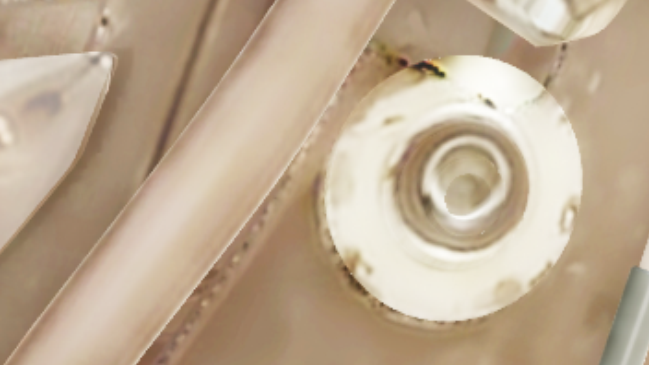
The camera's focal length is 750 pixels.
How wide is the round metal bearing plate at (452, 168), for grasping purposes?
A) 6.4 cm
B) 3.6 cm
A
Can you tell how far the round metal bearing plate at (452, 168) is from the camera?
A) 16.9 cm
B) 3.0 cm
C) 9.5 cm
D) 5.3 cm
A
